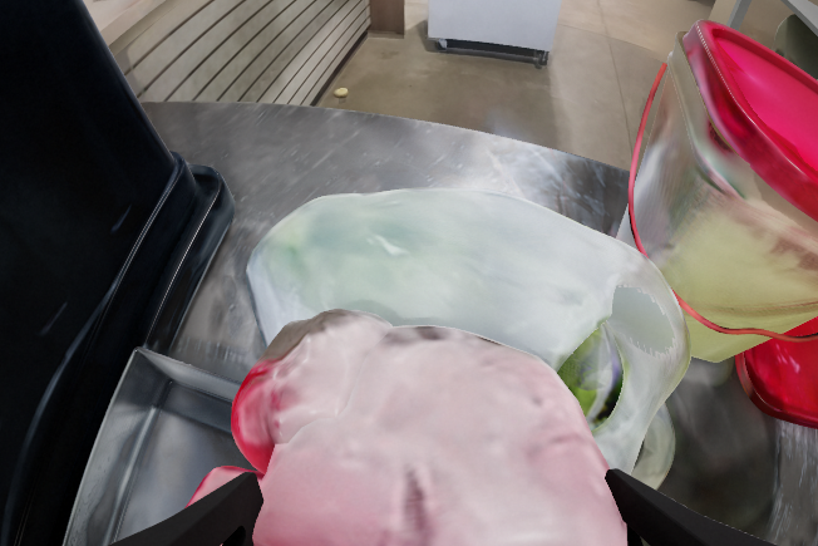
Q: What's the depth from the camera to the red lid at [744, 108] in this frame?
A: 13.9 cm
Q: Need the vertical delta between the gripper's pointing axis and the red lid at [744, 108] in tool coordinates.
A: 11.6 cm up
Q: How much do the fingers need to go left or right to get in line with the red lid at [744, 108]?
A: 13.9 cm to the right
